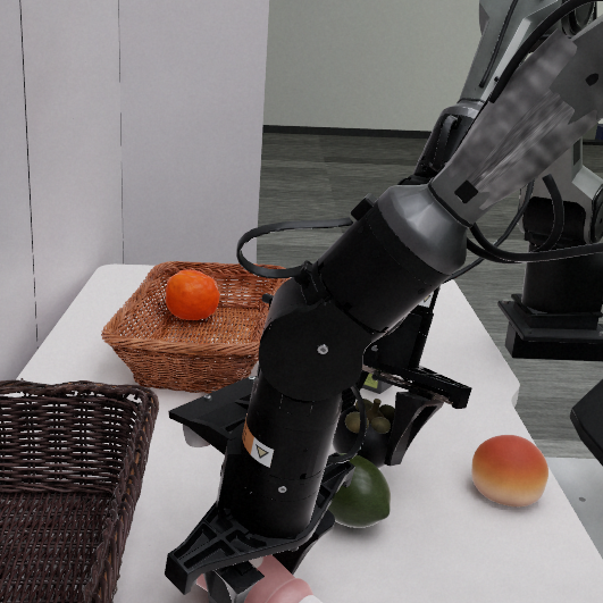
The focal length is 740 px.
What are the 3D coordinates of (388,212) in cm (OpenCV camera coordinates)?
(4.4, -4.5, 38.1)

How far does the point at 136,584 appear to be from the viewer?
1.851 feet

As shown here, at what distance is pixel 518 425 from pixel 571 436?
1.59 metres

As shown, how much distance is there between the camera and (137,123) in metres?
1.38

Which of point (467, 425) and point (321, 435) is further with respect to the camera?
point (467, 425)

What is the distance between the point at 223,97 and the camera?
60.75 inches

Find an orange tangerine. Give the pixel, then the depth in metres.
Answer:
(194,295), 0.979 metres

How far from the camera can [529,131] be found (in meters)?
0.35

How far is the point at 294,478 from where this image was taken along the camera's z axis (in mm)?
457

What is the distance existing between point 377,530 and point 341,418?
106 mm

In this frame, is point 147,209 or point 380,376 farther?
point 147,209

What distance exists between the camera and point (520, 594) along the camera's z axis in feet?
1.90

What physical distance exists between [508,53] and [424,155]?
124 mm

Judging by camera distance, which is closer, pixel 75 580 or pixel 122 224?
pixel 75 580

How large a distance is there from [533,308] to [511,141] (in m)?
0.65

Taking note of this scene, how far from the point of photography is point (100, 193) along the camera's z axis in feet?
4.12

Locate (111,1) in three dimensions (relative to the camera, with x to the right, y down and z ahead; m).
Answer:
(-0.316, -0.498, 1.232)

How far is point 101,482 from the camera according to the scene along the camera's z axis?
65.0cm
